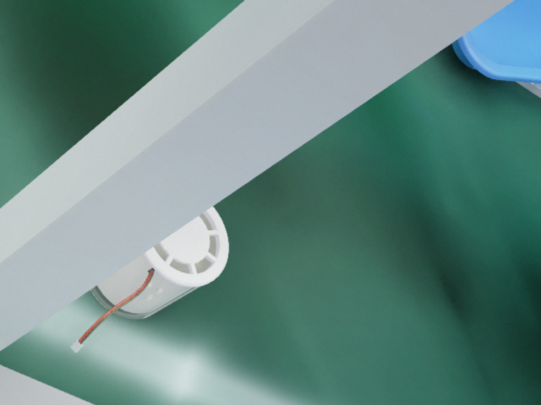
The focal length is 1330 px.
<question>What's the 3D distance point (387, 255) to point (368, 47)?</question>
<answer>496 millimeters</answer>
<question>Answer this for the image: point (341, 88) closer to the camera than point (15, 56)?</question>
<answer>yes</answer>
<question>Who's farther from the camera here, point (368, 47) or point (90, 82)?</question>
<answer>point (90, 82)</answer>
